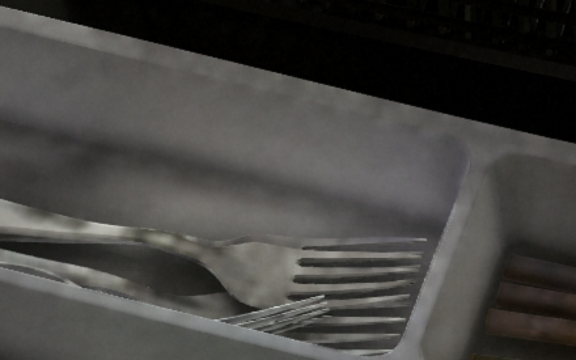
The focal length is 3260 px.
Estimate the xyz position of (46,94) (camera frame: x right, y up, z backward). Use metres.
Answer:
(-0.078, 0.027, -1.053)

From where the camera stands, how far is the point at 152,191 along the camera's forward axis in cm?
104.9

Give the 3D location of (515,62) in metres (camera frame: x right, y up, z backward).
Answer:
(0.074, 0.038, -1.065)

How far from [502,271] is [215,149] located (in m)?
0.101

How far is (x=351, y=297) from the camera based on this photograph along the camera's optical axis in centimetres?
102.0

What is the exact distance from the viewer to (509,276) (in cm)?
101.7

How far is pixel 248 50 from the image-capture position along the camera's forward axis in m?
1.088

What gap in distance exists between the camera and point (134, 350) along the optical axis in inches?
38.56

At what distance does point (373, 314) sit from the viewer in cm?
101.6

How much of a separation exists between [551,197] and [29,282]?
0.165 meters

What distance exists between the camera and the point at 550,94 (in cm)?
107.2

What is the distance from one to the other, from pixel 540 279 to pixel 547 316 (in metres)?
0.012

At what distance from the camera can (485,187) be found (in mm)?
998

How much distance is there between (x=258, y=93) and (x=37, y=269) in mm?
88
